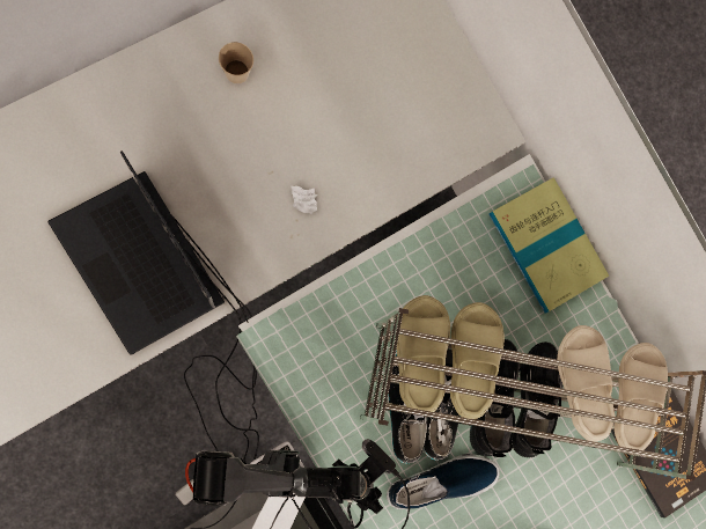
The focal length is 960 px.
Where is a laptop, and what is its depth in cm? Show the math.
Pixel: (135, 261)
Endpoints: (95, 195), (178, 329)
Apparent size = √((178 - 95)² + (329 - 195)²) = 158 px
True size ≈ 34.2 cm
Depth = focal length × true size / apparent size = 960 × 34.2 / 158 = 207.8 cm
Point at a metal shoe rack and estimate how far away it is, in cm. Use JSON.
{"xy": [396, 317], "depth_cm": 189.1}
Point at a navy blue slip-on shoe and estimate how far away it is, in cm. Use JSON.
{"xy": [478, 475], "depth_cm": 219.8}
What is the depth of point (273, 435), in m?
2.91
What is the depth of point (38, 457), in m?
2.76
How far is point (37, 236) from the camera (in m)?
2.08
